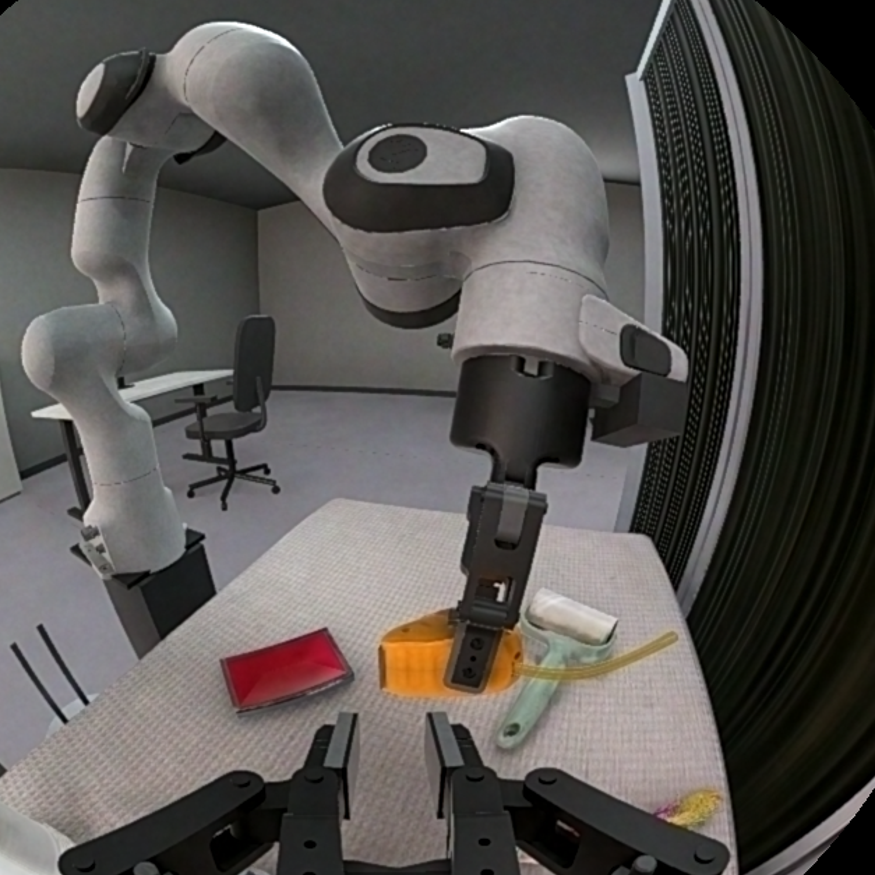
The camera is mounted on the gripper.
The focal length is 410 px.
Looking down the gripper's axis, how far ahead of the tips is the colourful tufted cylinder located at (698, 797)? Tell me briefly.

Approximately 70 millimeters.

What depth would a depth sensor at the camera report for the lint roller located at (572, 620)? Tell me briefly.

About 376 millimeters from the camera.

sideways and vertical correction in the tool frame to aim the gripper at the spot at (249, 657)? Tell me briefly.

Shift 144 millimeters left and 78 millimeters down.

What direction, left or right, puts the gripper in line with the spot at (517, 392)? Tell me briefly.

The spot at (517, 392)? right.

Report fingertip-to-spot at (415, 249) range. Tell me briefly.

It's 230 millimeters.

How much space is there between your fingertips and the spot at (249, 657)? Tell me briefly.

The gap is 308 millimeters.

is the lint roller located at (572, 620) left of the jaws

no

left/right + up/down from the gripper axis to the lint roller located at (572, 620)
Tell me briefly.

You'd move 195 millimeters right and 43 millimeters down.

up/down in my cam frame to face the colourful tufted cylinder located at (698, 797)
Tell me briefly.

Down, in the camera frame.

